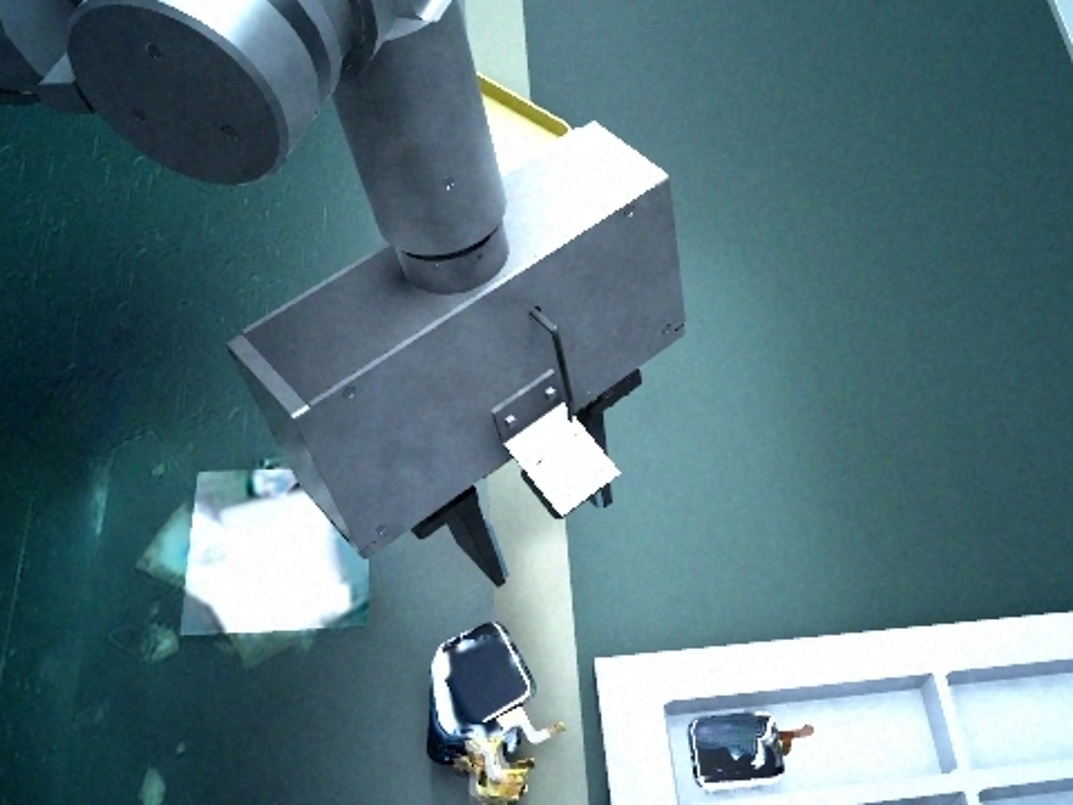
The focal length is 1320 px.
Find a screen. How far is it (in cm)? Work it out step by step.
Position in the image: (732, 736)
Opposite edges: (690, 755), (790, 744)
Apparent span = √((790 - 690)² + (755 - 744)²) = 101 px
Real span ≈ 5.2 cm
Depth = focal length · real span / apparent span = 1320 · 5.2 / 101 = 68.0 cm
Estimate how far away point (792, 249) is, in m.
0.87
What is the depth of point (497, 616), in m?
0.69
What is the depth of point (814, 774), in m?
0.67
